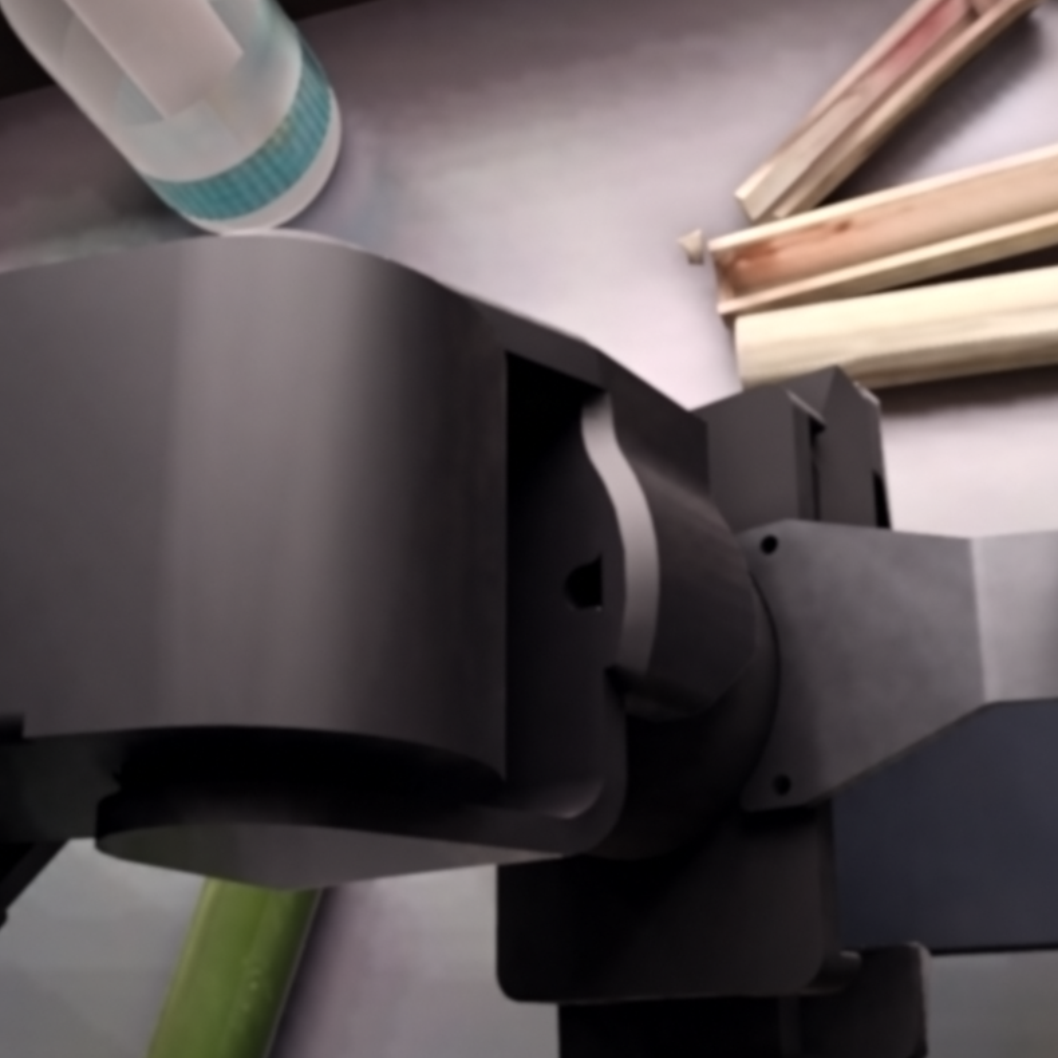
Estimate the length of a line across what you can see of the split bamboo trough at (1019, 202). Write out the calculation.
Real span ≈ 3.1 cm
Edges: (1007, 158), (1032, 249)
Span in pixels = sqrt((1032 - 1007)^2 + (249 - 158)^2) = 94 px
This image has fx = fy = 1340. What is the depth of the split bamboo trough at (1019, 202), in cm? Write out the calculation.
Depth = focal length * real span / span in pixels = 1340 * 3.1 / 94 = 44.2 cm
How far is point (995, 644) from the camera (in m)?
0.191
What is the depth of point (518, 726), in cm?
18.1
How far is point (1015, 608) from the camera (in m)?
0.192
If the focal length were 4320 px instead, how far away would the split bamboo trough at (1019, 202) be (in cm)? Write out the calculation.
Depth = focal length * real span / span in pixels = 4320 * 3.1 / 94 = 142.5 cm
